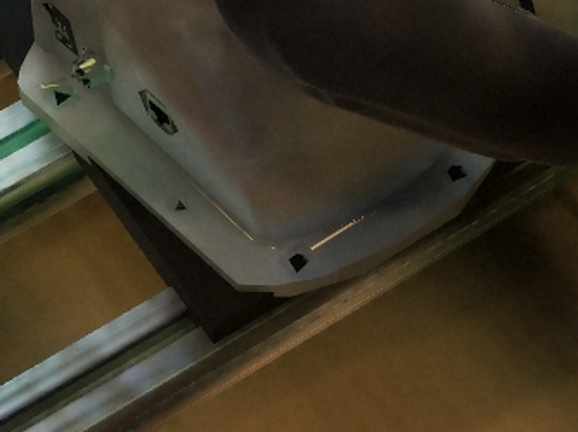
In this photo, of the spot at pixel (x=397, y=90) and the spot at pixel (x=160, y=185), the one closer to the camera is the spot at pixel (x=397, y=90).
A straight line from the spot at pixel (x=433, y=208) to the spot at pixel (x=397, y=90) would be 0.172m long.
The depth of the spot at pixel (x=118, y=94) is 1.018m.
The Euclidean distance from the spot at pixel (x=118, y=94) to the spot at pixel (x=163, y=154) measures 0.032m.
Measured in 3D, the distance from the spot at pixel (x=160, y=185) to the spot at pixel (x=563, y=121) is 0.199m.
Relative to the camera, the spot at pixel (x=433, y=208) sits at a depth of 1.003m.
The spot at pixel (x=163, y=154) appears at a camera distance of 1.018m.
